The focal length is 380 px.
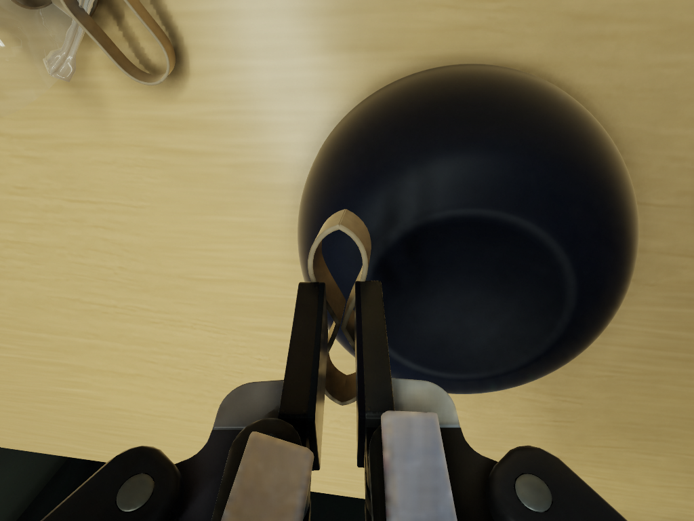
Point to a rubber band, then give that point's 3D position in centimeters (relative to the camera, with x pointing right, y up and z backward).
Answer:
[350,221], at (0.1, 1.0, -9.5)

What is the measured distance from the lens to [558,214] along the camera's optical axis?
0.438ft

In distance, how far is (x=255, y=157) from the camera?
0.681 feet

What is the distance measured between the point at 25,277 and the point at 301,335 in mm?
303

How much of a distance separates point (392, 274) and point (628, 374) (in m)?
0.20

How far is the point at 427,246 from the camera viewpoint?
14.6 centimetres

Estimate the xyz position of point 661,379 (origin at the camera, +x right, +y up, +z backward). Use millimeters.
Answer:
(202, -76, -243)

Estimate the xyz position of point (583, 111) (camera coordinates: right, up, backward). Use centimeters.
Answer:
(9.5, 6.0, -15.3)

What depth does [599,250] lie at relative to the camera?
0.14 m

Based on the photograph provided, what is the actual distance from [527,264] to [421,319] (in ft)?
0.16

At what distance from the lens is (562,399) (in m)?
0.26

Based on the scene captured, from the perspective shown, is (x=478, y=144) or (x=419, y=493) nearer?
(x=419, y=493)

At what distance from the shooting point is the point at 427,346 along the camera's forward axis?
17.1cm

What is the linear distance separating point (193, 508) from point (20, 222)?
0.28 m

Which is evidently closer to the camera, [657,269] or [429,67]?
[429,67]

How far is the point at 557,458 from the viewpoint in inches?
2.37

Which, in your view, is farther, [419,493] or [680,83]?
[680,83]

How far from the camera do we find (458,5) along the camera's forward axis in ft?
0.53
